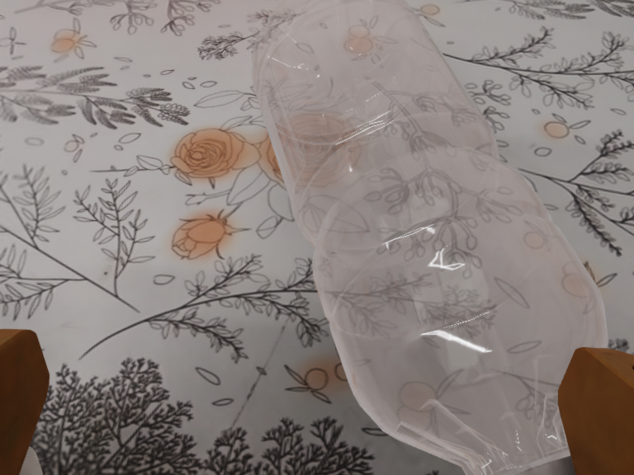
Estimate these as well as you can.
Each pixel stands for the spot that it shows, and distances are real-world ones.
(1) I want to know how far the point at column 627, row 189 is from the point at column 36, row 346. No need to be exact.
Solution: Straight line: 20 centimetres.
(2) I want to know how far the point at column 229, row 328 is from the point at column 200, row 64. No need to be exact.
Solution: Straight line: 13 centimetres.
(3) I want to know how far the point at column 64, row 151 is from the point at column 596, row 414. No need to be exact.
Solution: Straight line: 21 centimetres.
(4) Estimate depth: the point at column 596, row 414. No need to be exact.
Solution: The camera is 9 centimetres from the point at column 596, row 414.
(5) Work out how far the point at column 64, row 151 is from the camera's viewpoint. No need to be exact.
Solution: The depth is 22 centimetres.
(6) What's the z-distance of the point at column 229, row 328 from the camera? No need to be exact.
Solution: 17 centimetres, roughly.
(7) The point at column 36, row 346 closer than the point at column 319, row 309?
Solution: Yes.
